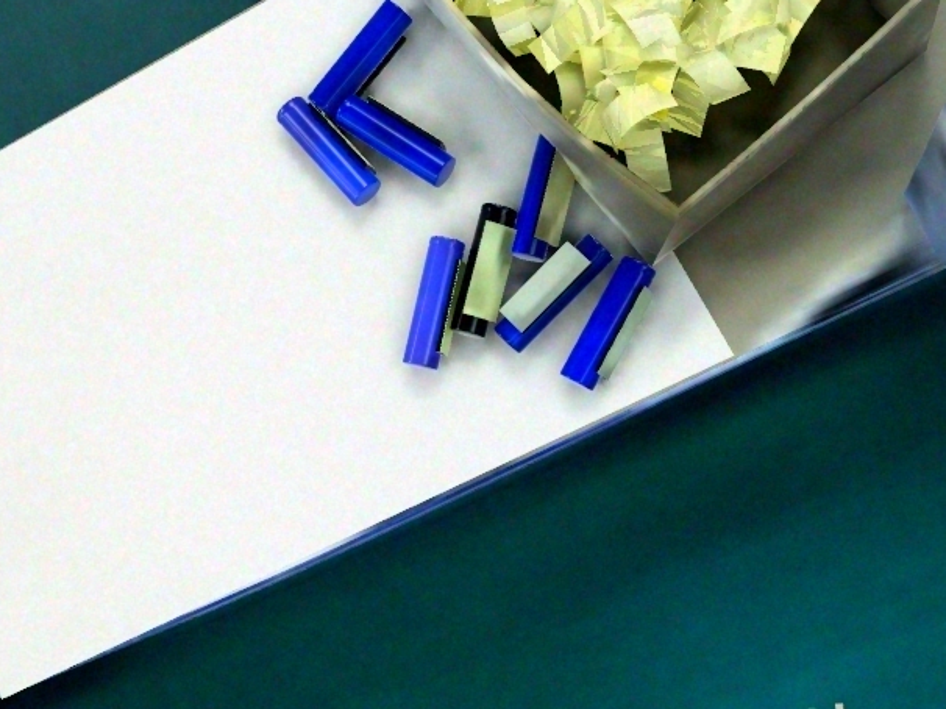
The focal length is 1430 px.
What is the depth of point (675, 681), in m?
0.70
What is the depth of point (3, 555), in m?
0.80
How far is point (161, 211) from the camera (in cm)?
79.6
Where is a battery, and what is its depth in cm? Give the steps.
Location: (537, 199)
Edges: (522, 194), (568, 205)
Span in the image = √((568 - 522)² + (205 - 194)²) = 47 px
Actual span ≈ 2.3 cm
Depth = focal length × actual span / span in the image = 1430 × 2.3 / 47 = 70.0 cm
